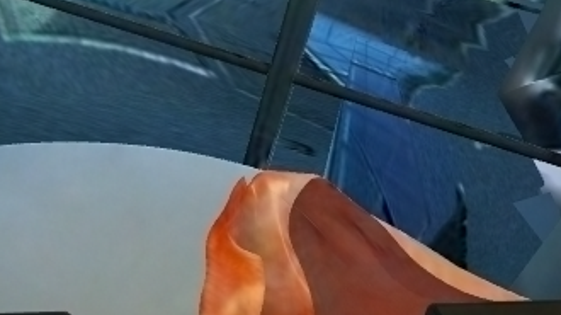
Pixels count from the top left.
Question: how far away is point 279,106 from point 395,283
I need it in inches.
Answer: around 38.9 inches

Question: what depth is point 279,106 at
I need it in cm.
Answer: around 123.5 centimeters

